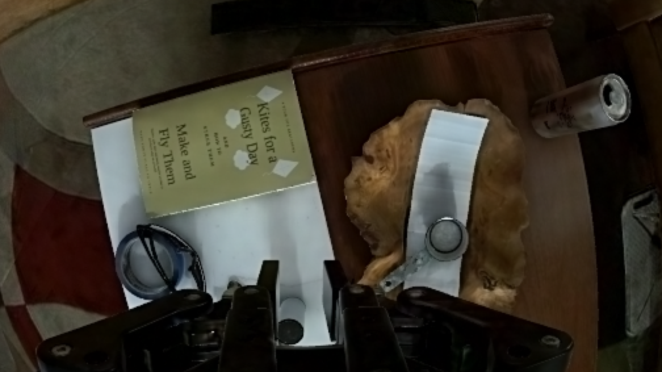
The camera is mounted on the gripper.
Aiming the tool tip at the book located at (254,141) without moving forward requires five centimetres left and six centimetres up.
The horizontal and vertical correction to target the white paper strip located at (439,150) is eighteen centimetres right and five centimetres up.
The z-distance from the camera to the white paper strip located at (439,150) is forty-four centimetres.
Relative to the jaws and in their own frame, the blue tape roll located at (163,291) is seventeen centimetres left, thirteen centimetres down and twenty-eight centimetres forward.
From the end effector fingertips to the brown irregular bowl located at (490,193) it is thirty-seven centimetres.
